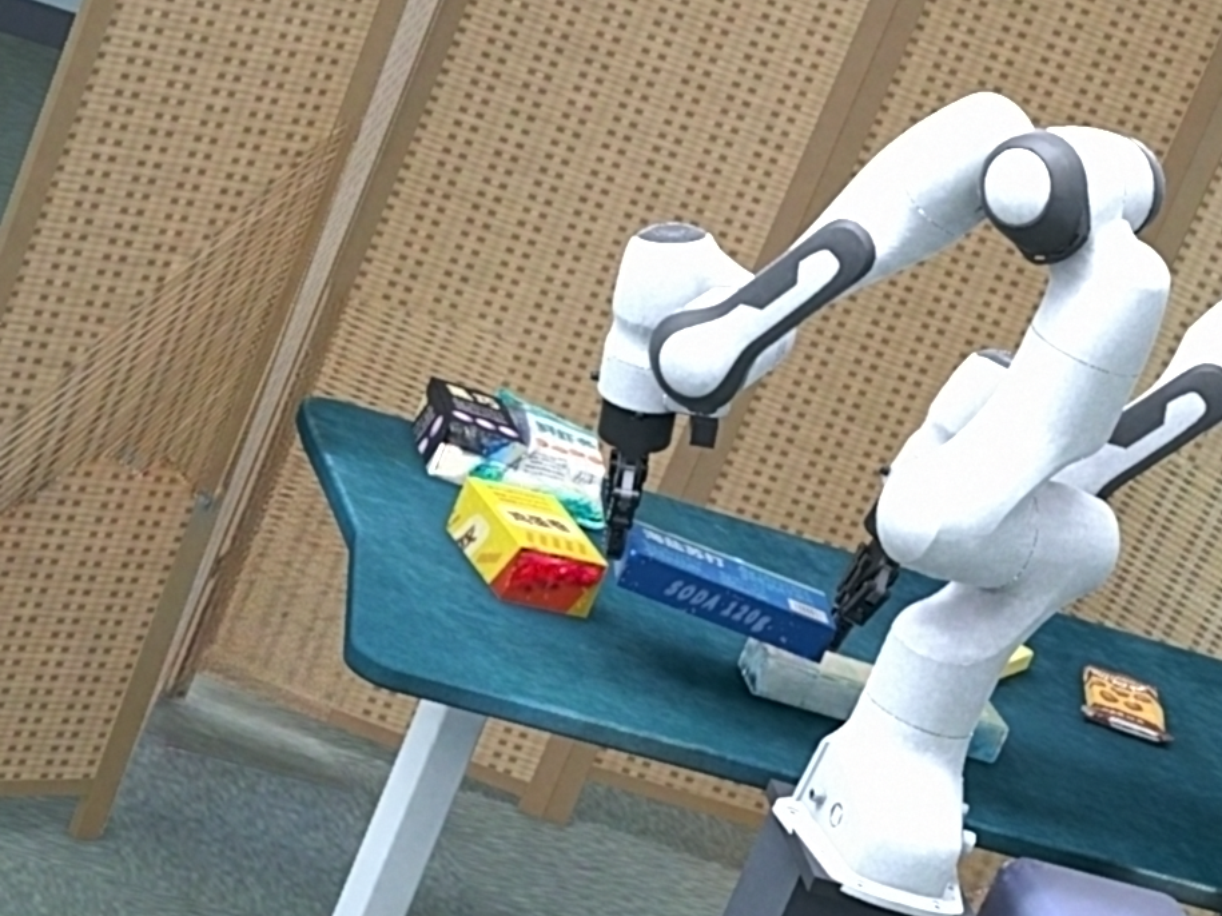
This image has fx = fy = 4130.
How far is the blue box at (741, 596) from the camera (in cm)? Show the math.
True size ~ 22.8 cm
Edges: (623, 551), (834, 633)
Size in the image = sqrt((834 - 623)**2 + (633 - 551)**2) = 226 px
Depth = focal length * true size / size in the image = 4130 * 22.8 / 226 = 416.7 cm
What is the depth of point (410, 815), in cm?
434.1
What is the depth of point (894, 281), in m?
5.346
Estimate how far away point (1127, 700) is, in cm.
461.8
